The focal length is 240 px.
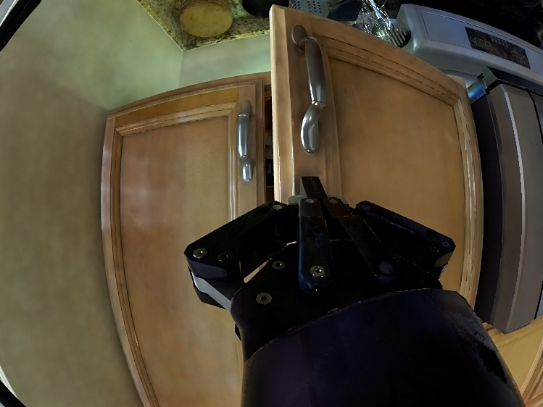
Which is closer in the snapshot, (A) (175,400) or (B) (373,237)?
(B) (373,237)

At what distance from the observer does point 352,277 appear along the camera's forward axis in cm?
7.9

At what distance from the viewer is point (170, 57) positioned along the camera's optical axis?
0.661 m

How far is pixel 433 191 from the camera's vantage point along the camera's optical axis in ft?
0.794

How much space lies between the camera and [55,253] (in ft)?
0.972

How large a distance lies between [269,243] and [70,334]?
485 mm

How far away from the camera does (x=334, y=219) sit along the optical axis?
110 millimetres

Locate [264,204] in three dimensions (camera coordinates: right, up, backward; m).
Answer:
(-0.003, -0.001, -0.122)

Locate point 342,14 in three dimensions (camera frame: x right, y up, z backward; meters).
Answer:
(0.167, 0.446, -0.410)

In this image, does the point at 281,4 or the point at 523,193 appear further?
the point at 281,4

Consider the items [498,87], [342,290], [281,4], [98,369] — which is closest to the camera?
[342,290]

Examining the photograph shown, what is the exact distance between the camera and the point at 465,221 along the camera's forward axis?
267 millimetres

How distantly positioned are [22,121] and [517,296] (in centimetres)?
82.1

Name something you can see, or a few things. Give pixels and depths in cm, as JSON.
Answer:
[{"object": "dark utensil", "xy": [340, 12], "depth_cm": 41.3}, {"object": "round mat", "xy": [199, 20], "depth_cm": 59.3}]

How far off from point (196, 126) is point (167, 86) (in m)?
0.453

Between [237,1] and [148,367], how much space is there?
1100 mm

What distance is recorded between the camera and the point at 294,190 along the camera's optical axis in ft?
0.571

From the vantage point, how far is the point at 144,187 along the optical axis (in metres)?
0.388
